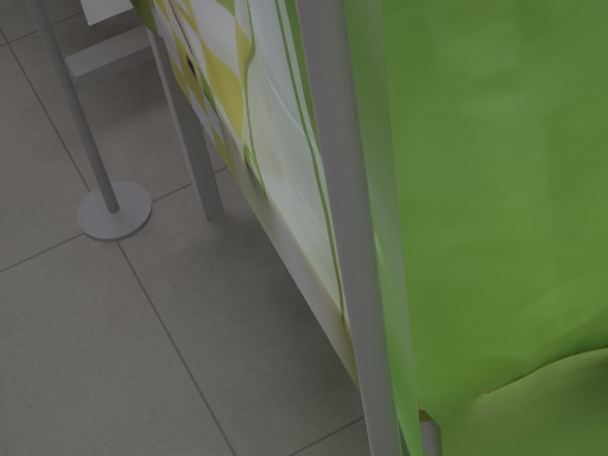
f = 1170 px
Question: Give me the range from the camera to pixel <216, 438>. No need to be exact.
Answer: 180 centimeters

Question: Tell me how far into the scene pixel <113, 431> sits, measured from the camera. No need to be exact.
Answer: 183 centimeters

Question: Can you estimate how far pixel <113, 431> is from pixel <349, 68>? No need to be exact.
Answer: 139 centimeters

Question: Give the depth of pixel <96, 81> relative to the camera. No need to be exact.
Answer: 237 centimeters

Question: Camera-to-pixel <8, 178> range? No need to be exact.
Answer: 223 centimeters

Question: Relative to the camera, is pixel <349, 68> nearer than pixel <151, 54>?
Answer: yes

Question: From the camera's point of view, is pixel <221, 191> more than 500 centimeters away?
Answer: no

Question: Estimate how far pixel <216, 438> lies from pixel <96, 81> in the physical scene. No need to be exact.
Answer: 89 centimeters

